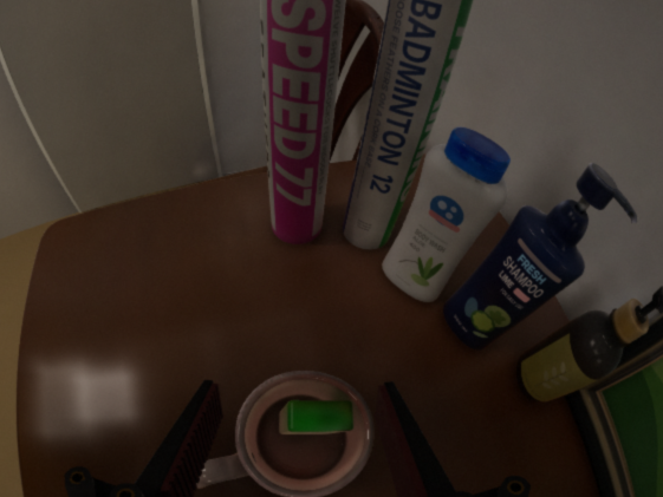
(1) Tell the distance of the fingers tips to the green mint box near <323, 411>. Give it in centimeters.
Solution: 6.1 cm
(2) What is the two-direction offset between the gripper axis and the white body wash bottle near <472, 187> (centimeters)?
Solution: 13.8 cm right, 11.2 cm up
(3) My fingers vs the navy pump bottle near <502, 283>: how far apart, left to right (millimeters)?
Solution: 183 mm right
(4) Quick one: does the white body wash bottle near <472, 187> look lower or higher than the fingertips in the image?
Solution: higher
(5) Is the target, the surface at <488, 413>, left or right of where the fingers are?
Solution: right
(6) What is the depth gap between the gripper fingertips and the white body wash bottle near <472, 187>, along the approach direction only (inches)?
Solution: 3.6 in
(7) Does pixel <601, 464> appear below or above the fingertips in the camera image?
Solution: below
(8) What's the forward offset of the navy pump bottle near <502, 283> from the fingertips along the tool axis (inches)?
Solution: 3.9 in
